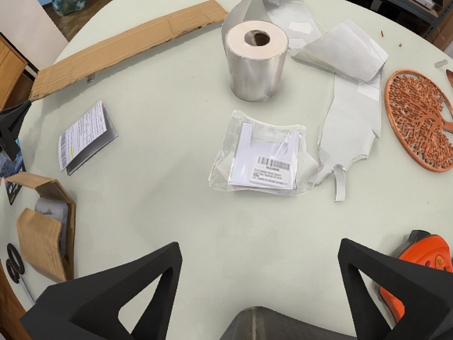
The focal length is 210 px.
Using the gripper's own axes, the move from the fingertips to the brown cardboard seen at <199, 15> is 10.6 centimetres to the left, 24.0 centimetres up and 30.1 centimetres forward.
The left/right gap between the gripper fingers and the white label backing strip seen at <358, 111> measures 15.3 centimetres to the right.
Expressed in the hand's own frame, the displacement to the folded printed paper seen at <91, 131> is 23.7 centimetres to the left, 4.5 centimetres up and 15.5 centimetres forward.
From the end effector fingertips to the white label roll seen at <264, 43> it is 23.2 centimetres.
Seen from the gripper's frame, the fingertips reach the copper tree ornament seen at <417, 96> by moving 30.2 centimetres to the right, 10.2 centimetres up and 24.1 centimetres forward.
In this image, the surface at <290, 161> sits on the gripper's right.
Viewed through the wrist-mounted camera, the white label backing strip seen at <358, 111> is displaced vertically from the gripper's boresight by 6.4 centimetres up.
